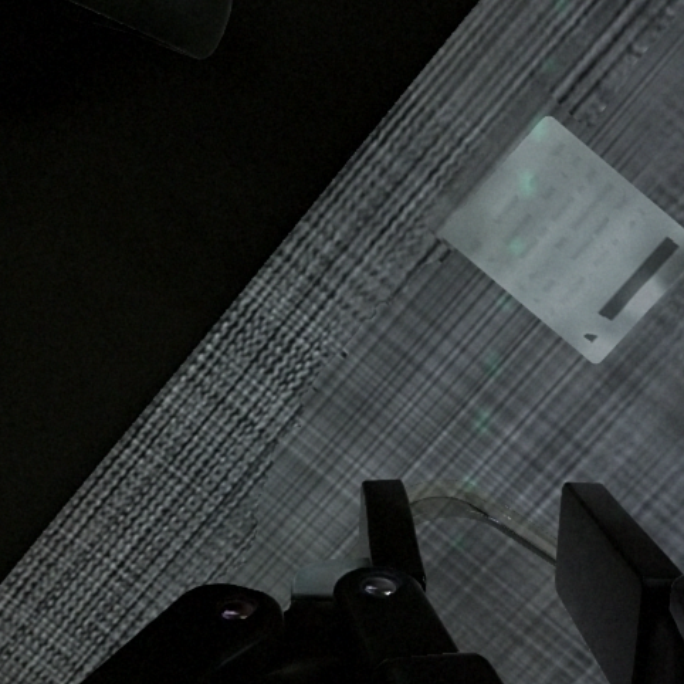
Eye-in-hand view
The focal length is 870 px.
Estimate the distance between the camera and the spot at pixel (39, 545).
Estimated at 27.5 cm.

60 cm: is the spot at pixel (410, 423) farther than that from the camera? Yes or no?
No

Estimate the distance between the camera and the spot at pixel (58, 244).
Roughly 25.4 cm from the viewpoint.

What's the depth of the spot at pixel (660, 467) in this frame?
Depth: 27.3 cm.

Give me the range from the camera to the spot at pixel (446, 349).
I'd estimate 26.2 cm.

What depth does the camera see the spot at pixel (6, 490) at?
It's roughly 27.2 cm from the lens.

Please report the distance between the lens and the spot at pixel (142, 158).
Estimated at 24.8 cm.

